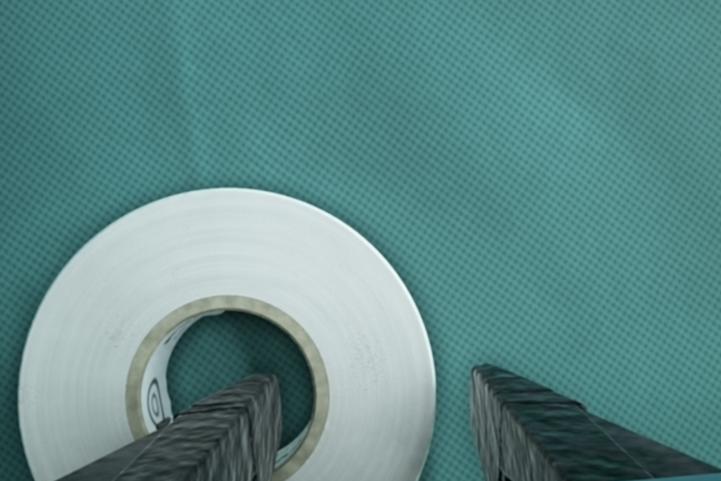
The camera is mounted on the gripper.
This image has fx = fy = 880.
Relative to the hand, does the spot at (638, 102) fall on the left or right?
right
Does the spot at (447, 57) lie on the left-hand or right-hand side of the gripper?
From what I can see, right.
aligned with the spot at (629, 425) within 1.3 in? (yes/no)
No.
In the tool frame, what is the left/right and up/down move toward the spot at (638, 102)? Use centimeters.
The gripper should go 5.7 cm right and 3.9 cm up.
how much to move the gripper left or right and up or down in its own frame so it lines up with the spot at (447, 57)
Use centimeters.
Move 1.6 cm right and 4.8 cm up.
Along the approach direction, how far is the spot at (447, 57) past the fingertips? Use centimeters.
4.7 cm.
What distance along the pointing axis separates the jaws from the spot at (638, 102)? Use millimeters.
Approx. 42 mm.
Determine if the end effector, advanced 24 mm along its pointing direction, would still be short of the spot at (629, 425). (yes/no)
No.
